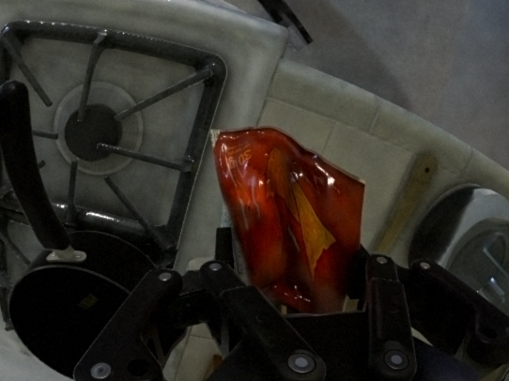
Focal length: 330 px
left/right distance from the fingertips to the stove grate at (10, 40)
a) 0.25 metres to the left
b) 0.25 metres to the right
a)
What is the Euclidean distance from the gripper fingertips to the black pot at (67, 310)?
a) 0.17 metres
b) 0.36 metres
b)
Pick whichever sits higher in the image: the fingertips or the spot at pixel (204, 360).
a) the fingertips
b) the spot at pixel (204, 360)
a)
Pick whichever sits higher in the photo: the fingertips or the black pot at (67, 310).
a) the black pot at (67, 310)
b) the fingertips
b)
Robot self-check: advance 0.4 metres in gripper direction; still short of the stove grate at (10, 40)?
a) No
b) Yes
a)
